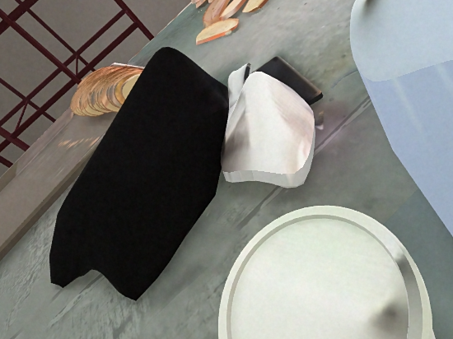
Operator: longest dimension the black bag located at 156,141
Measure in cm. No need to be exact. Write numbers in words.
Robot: Thirty centimetres.
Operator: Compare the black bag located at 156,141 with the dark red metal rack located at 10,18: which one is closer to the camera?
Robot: The black bag.
